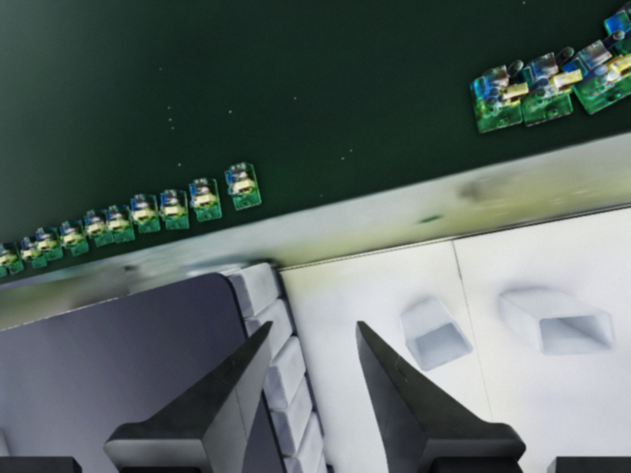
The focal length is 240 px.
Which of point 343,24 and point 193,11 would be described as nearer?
point 343,24

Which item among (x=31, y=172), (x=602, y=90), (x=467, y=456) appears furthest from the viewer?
(x=31, y=172)

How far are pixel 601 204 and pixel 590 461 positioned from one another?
189 mm

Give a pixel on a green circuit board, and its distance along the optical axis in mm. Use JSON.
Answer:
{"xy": [614, 85], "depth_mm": 175}

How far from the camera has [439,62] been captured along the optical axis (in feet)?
0.67

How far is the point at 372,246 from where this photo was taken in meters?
0.21

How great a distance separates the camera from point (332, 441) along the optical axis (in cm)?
23.6

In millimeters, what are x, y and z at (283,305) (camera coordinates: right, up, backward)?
(-30, -65, -231)

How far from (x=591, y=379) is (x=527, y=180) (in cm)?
15.5

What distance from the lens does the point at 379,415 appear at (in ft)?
0.34

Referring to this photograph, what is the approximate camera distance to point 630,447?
0.581ft

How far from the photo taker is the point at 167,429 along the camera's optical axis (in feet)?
0.23

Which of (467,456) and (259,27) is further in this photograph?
(259,27)

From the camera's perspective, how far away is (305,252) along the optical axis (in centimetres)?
23.0

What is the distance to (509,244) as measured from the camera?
187 millimetres

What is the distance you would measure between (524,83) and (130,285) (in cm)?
42.4

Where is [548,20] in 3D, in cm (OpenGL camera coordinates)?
(17.7, 16.4, -18.5)

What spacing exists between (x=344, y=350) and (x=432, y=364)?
0.08 meters
